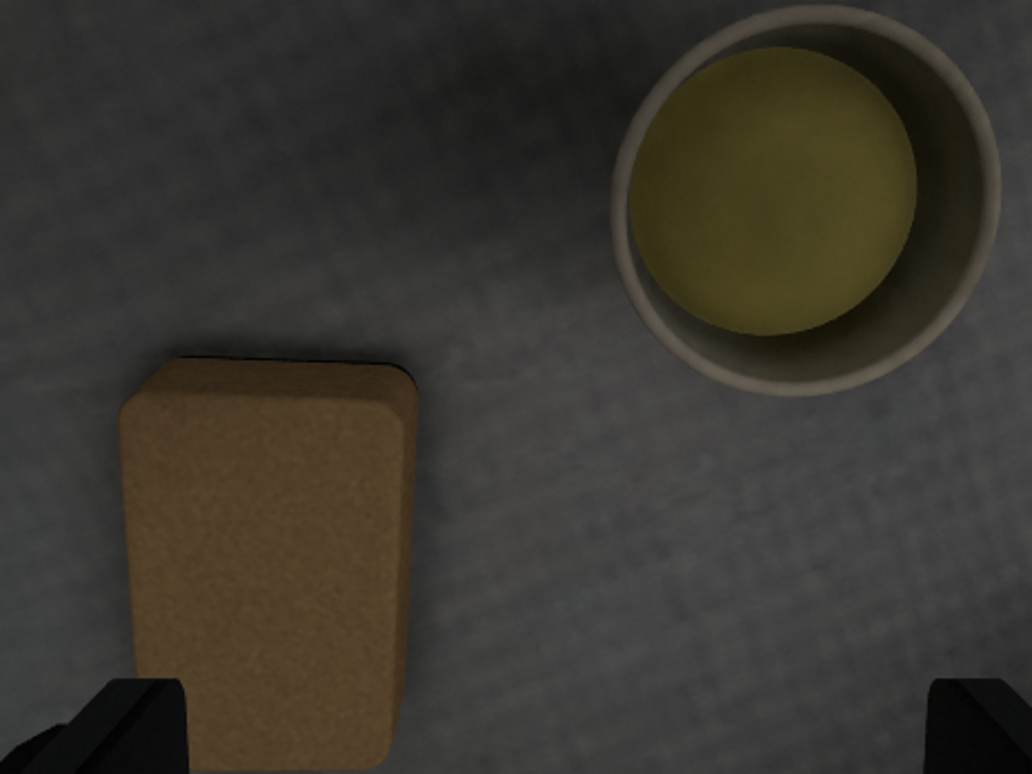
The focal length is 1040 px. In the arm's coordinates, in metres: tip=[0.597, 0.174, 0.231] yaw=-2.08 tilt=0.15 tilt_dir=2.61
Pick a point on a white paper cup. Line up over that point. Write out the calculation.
White paper cup: at (877, 47)
Going straight down, the gripper lands at: (554, 365)
Gap right in the image ≈ 0.060 m
Gap up in the image ≈ 0.082 m
Image right, in the arm's axes = (cos(yaw), sin(yaw)) = (cos(-2.08), sin(-2.08)) = (-0.487, -0.873)
Image up, in the arm's axes = (-sin(yaw), cos(yaw)) = (0.873, -0.487)
Move = gap right × image right + gap up × image up = 0.060 × (-0.487, -0.873) + 0.082 × (0.873, -0.487) = (0.042, -0.092) m
New position = tip + move = (0.597, 0.174) + (0.042, -0.092) = (0.639, 0.082) m
Distance to move = √(0.042² + (-0.092)²) = 0.101 m
Lined up before moving (within 0.02 m)? 0.101 ≥ 0.02, so no
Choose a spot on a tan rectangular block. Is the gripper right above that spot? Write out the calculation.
Tan rectangular block: at (299, 650)
Going straight down, the gripper lands at: (554, 365)
Gap right in the image ≈ -0.066 m
Gap up in the image ≈ -0.069 m
Image right, in the arm's axes = (cos(yaw), sin(yaw)) = (cos(-2.08), sin(-2.08)) = (-0.487, -0.873)
Image up, in the arm's axes = (-sin(yaw), cos(yaw)) = (0.873, -0.487)
Move = gap right × image right + gap up × image up = -0.066 × (-0.487, -0.873) + (-0.069) × (0.873, -0.487) = (-0.028, 0.091) m
New position = tip + move = (0.597, 0.174) + (-0.028, 0.091) = (0.569, 0.265) m
Distance to move = √((-0.028)² + 0.091²) = 0.095 m
Lined up (within 0.02 m)? 0.095 ≥ 0.02, so no
